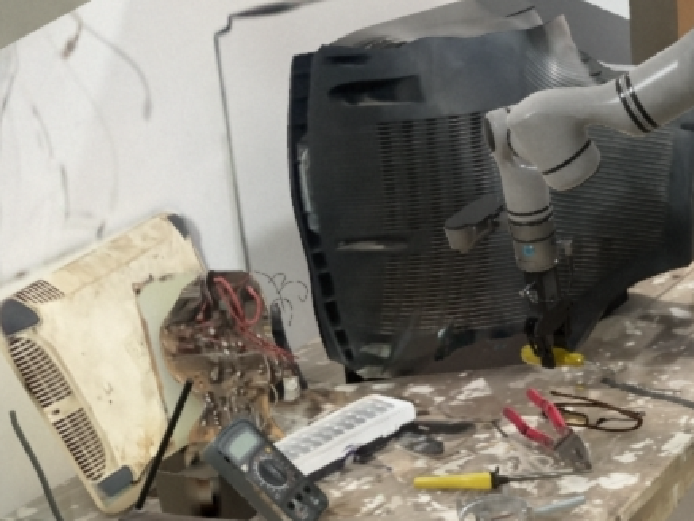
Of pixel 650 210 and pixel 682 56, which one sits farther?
pixel 650 210

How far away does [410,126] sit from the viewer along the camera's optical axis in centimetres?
210.1

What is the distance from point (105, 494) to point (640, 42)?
7.257 feet

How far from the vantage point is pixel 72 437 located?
6.175 ft

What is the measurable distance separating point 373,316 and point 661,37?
5.771 feet

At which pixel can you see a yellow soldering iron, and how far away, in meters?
[477,482], 1.851 meters

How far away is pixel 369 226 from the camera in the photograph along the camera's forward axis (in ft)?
6.982

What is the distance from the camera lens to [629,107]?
65.78 inches

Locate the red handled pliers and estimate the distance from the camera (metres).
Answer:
[578,453], 1.882 metres

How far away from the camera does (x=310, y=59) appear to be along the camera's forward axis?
2.068m

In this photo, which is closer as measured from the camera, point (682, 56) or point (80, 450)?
point (682, 56)

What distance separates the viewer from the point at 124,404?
1942mm

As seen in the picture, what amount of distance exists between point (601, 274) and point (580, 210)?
9.2 cm

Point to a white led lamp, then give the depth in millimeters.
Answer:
(364,424), 1999 millimeters

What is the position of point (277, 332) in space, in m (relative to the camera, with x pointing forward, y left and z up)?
(2.179, 0.097, -0.100)

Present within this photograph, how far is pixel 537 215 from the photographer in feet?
6.463

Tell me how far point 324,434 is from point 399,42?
21.26 inches

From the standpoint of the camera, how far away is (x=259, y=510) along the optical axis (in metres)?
1.784

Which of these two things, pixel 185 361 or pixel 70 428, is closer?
pixel 70 428

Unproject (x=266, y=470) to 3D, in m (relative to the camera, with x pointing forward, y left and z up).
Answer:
(1.799, 0.093, -0.242)

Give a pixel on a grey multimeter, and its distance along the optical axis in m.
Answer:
[250,470], 1.789 m
